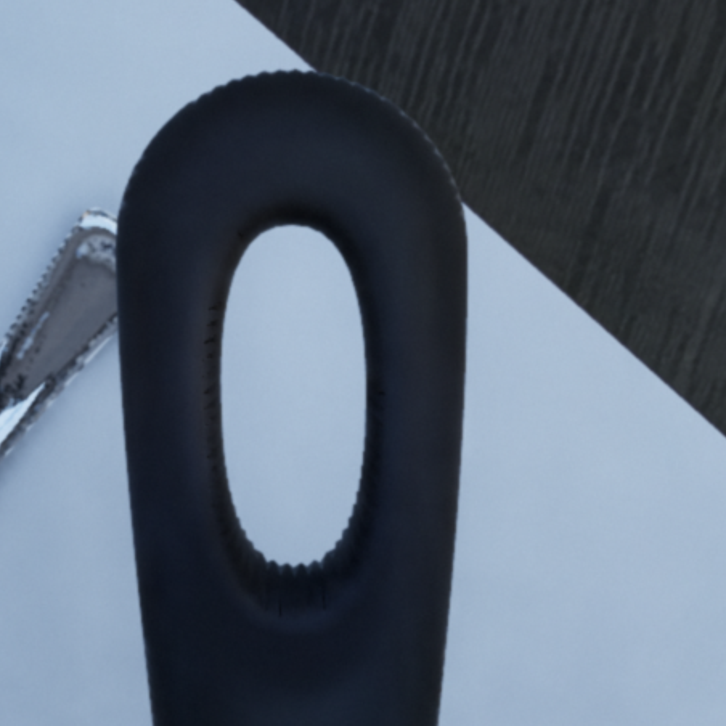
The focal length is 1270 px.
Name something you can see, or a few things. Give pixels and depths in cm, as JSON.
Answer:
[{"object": "fork", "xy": [32, 368], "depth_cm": 21.3}]

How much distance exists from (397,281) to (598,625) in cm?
15.2

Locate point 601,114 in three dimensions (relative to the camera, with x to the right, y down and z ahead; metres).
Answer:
(0.152, -0.159, 0.838)

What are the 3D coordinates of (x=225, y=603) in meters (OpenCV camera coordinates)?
(-0.011, 0.019, 0.098)

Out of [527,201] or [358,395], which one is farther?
[527,201]

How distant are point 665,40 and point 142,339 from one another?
2.594 feet

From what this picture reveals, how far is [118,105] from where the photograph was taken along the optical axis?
8.21 inches

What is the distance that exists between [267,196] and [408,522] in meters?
0.027

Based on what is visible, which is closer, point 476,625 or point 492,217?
point 476,625

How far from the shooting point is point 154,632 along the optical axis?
0.329 feet

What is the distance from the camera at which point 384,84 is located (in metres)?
0.823

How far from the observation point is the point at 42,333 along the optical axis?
0.212 meters

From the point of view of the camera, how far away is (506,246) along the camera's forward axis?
0.217 m

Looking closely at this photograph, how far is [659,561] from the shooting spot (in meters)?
0.230

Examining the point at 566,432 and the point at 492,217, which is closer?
the point at 566,432

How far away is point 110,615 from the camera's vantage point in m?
0.226

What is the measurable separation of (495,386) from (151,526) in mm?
131

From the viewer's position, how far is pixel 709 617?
0.764ft
